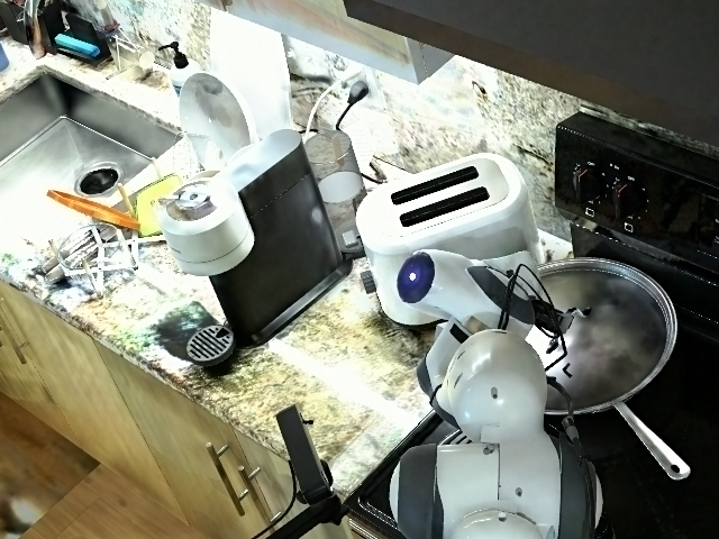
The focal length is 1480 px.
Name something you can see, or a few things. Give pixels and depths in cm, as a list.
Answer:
- orange disc (101, 213): 270.5 cm
- stove knob (622, 197): 214.9 cm
- coffee maker (279, 219): 245.0 cm

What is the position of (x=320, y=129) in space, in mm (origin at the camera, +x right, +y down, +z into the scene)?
(-76, -273, 2903)

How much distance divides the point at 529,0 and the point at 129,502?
227.2 cm

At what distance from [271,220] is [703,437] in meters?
0.785

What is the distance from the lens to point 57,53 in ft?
11.000

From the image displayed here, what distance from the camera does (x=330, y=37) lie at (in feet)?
6.702

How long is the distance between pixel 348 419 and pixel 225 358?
0.257 metres

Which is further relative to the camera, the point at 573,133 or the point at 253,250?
the point at 253,250

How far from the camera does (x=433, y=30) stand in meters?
1.616

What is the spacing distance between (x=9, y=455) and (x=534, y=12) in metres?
2.546

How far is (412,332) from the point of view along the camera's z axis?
2.464 m

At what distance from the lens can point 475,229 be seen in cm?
234.1

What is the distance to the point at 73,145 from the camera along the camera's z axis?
10.978ft

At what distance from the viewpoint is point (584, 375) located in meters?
2.157

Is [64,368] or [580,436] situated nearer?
[580,436]

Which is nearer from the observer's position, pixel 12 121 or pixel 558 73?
pixel 558 73

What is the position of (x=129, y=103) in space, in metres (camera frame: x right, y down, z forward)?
(-0.485, -0.350, 3.142)

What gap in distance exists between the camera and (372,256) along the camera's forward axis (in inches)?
93.55
